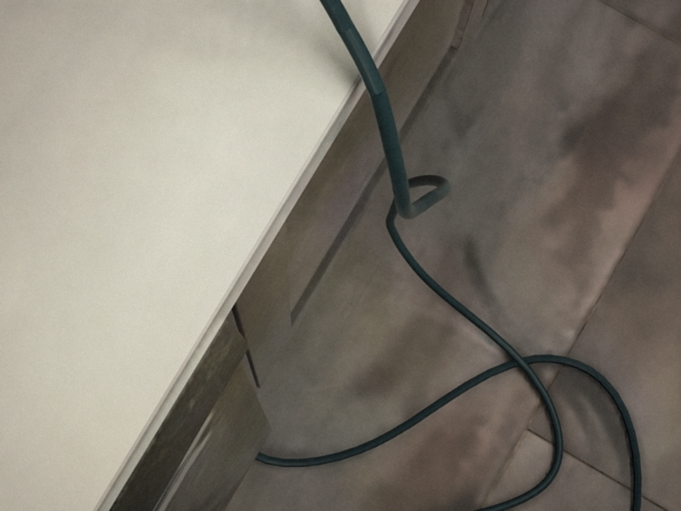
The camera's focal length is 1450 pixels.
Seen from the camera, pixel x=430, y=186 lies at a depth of 5 feet.
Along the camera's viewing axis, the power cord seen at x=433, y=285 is 5 feet out.
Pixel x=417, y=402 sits 5 feet from the camera.
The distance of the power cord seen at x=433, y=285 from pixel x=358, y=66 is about 3 feet.
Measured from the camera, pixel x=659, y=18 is 5 feet away.
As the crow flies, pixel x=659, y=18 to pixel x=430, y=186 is 1 foot.
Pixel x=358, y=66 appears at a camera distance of 2 feet.
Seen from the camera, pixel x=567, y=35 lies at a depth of 5 feet.
